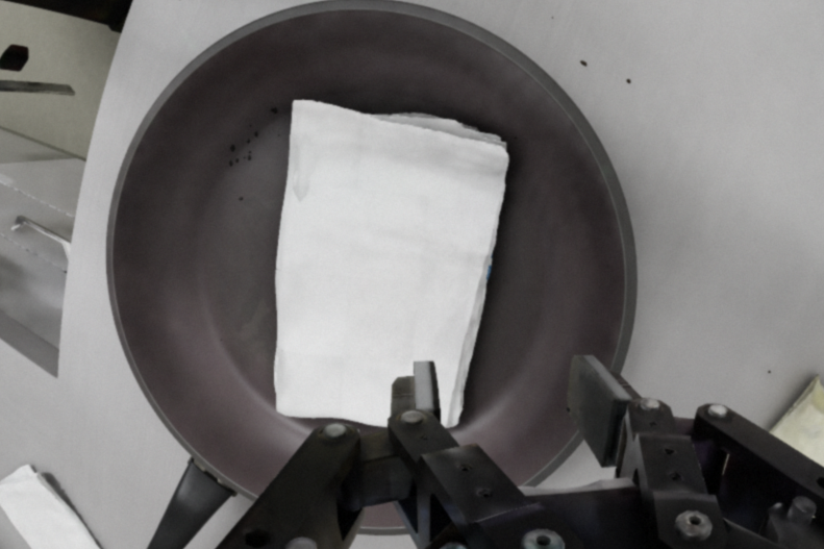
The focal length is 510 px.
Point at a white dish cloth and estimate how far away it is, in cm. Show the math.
Location: (415, 230)
Edges: (368, 425), (403, 113)
Size in pixels = √((403 - 368)² + (425 - 113)²) = 314 px
Physical size ≈ 18.9 cm
Distance from the camera = focal length × physical size / size in pixels = 510 × 18.9 / 314 = 30.7 cm
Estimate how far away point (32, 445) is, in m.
0.451
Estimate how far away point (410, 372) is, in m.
0.301
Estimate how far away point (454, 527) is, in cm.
8.7
